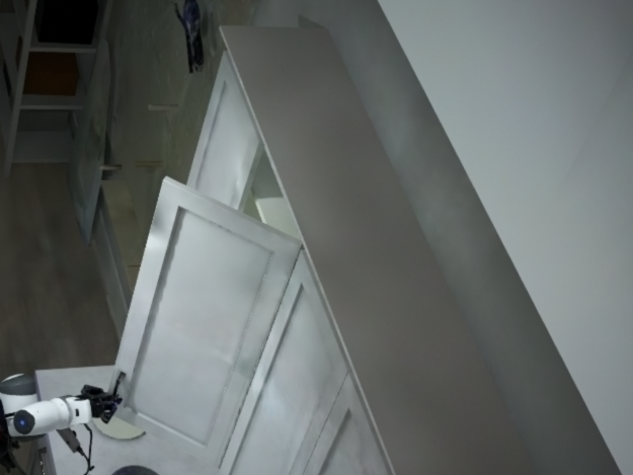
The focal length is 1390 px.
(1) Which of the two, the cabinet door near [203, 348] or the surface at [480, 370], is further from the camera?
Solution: The cabinet door near [203, 348]
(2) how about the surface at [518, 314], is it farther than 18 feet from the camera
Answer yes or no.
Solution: No
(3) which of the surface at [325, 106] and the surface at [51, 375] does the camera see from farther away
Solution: The surface at [51, 375]
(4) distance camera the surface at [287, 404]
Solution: 11.7 feet
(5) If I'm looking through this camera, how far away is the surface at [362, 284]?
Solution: 10.9 feet
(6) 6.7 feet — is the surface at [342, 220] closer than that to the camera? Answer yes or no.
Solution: No
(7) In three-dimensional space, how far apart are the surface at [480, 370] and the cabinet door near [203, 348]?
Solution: 2.9 feet
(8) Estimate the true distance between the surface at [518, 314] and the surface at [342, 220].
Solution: 1.9 feet
